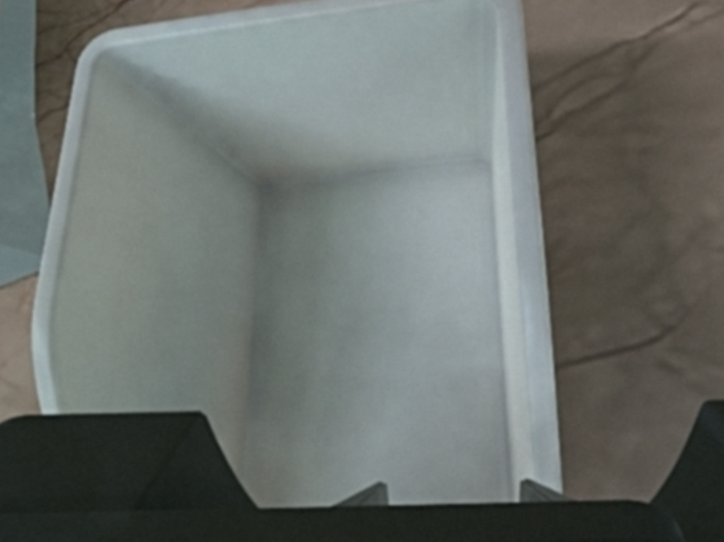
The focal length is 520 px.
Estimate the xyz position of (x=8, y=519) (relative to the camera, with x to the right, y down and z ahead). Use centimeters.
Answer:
(-2.4, 1.7, 4.2)

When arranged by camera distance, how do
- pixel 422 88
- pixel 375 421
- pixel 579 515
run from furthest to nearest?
pixel 375 421 > pixel 422 88 > pixel 579 515

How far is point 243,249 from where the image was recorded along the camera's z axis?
1.137 feet

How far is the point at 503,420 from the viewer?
11.22 inches

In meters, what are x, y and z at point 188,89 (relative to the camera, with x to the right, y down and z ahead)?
(-0.084, -0.094, 0.283)

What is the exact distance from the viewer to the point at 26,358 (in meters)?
0.41

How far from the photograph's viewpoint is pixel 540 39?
0.33 m

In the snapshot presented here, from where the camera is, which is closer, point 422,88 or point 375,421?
point 422,88

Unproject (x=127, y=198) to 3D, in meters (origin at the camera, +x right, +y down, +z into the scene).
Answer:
(-0.107, -0.036, 0.268)

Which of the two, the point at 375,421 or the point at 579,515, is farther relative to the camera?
the point at 375,421

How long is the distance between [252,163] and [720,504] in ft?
1.10

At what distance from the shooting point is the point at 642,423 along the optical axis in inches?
10.38

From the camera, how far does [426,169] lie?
0.34 m

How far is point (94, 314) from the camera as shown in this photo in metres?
0.25

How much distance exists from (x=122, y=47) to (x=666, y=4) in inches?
12.68

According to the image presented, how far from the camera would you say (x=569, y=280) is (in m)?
0.29

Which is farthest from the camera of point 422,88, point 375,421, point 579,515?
point 375,421

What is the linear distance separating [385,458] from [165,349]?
132 mm

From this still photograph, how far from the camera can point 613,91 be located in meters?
0.31

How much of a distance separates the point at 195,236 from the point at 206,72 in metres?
0.09

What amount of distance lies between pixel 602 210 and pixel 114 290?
0.26m

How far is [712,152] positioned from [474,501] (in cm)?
24.7
